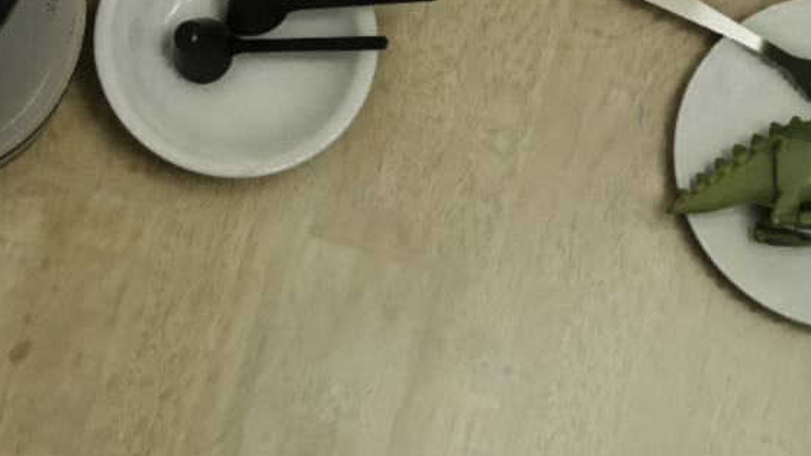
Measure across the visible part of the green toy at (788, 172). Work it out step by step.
Actual size ≈ 6.4 cm
Edges: (785, 246), (791, 119)
Apparent size = √((791 − 785)² + (246 − 119)²) = 127 px
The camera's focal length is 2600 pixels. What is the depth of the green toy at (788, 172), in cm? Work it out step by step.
Distance from the camera = focal length × actual size ÷ apparent size = 2600 × 6.4 ÷ 127 = 131.0 cm
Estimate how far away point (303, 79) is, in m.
1.32
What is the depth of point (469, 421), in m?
1.29
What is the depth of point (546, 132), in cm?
132.9
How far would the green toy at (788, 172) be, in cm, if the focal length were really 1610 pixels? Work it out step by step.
Distance from the camera = focal length × actual size ÷ apparent size = 1610 × 6.4 ÷ 127 = 81.1 cm
